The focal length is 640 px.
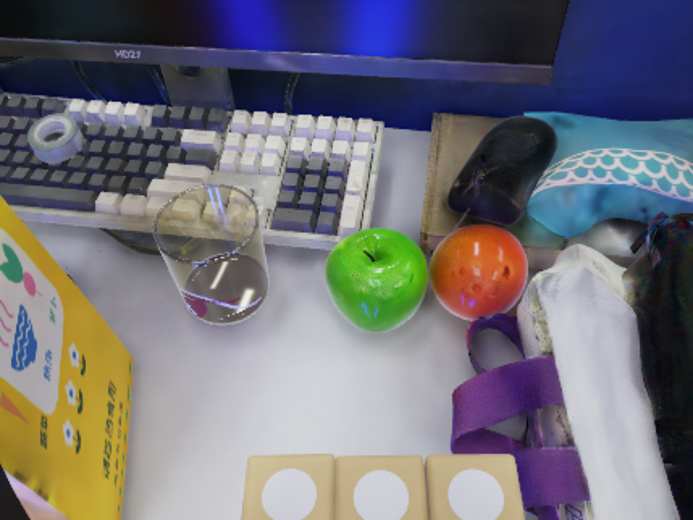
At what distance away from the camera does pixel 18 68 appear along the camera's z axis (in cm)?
70.3

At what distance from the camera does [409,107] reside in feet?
2.119

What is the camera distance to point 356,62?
17.70 inches

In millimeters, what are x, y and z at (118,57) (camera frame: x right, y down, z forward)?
(-169, -150, 474)

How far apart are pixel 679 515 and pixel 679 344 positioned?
0.342 feet

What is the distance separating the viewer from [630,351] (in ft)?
1.403

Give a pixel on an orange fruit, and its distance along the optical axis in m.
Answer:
(495,270), 0.460 m

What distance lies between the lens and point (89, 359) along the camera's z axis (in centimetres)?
42.2

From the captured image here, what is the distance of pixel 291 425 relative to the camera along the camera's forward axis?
1.539 ft

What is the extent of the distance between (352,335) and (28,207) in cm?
31.6

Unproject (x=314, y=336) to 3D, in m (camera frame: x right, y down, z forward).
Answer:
(-0.026, 0.062, 0.516)

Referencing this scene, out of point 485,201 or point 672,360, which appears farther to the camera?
point 485,201

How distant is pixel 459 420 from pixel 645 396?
12.1 centimetres

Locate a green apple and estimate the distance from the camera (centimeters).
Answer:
(393, 285), 46.6 centimeters

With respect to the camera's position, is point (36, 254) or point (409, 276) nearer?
point (36, 254)

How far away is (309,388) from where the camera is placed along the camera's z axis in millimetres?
487

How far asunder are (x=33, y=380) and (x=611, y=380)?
1.128 feet

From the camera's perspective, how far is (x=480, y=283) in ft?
1.513

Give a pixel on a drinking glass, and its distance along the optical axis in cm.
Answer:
[230,281], 47.9 cm

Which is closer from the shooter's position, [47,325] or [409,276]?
[47,325]
